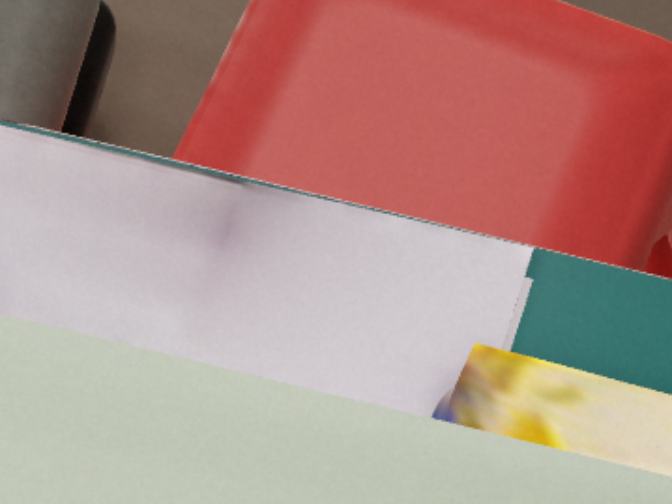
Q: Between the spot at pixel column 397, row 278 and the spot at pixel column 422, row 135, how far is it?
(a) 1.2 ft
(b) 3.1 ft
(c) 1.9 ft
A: (a)
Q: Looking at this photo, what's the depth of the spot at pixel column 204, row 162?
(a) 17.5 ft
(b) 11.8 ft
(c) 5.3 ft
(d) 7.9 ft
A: (d)
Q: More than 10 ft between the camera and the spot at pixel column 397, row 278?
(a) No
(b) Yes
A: (a)
